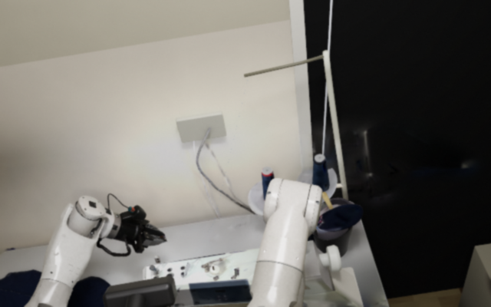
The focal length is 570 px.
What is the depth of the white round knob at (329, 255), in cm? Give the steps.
True size: about 6.9 cm
Endpoints: (327, 246), (333, 272)
Size in the image = sqrt((333 - 327)^2 + (272 - 246)^2) = 27 px
Distance = focal length * true size / size in the image = 570 * 6.9 / 27 = 145.7 cm
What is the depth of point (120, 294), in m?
0.983
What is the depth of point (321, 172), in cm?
167.7
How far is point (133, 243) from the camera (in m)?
1.583
